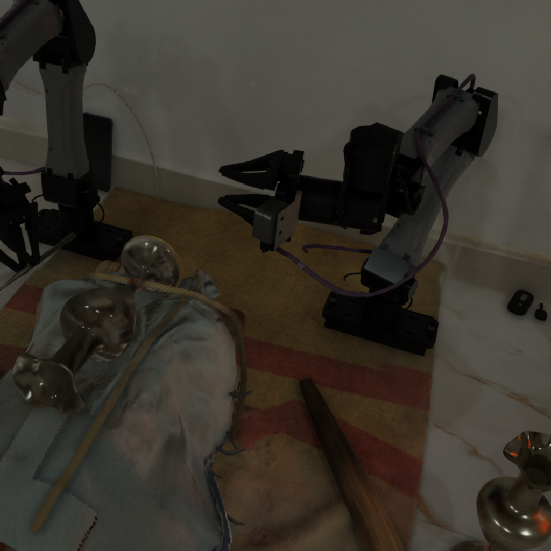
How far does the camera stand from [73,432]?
65.3 cm

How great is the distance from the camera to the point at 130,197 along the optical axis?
4.764ft

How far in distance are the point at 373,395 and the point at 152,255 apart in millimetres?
461

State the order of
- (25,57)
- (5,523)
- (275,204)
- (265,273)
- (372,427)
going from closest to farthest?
1. (5,523)
2. (275,204)
3. (25,57)
4. (372,427)
5. (265,273)

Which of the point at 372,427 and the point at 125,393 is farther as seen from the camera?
the point at 372,427

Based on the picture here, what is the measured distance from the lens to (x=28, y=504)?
0.603m

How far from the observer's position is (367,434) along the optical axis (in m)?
1.007

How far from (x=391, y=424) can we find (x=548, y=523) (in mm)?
318

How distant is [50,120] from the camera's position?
1093mm

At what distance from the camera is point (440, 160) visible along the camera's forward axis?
3.374 ft

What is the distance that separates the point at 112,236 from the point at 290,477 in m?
0.590

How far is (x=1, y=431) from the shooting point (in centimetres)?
65.9

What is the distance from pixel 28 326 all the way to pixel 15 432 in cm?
48.4

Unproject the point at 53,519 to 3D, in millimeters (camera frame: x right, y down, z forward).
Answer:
(-203, 224, 598)

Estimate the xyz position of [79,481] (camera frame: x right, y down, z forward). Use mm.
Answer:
(-186, 196, 621)

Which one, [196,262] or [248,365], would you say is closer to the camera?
[248,365]

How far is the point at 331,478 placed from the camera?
93.9cm
